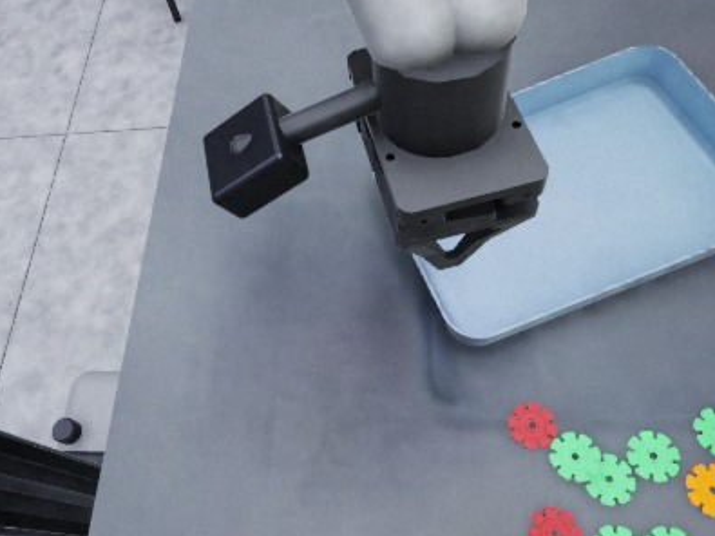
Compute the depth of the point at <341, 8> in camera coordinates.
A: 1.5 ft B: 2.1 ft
B
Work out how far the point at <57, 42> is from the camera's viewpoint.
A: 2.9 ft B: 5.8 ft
B
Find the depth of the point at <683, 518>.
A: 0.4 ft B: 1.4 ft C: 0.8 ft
B
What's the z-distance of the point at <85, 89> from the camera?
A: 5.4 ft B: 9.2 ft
A
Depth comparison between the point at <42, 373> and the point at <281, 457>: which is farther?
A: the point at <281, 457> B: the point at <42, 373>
B
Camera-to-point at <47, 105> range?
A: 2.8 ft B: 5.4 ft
B
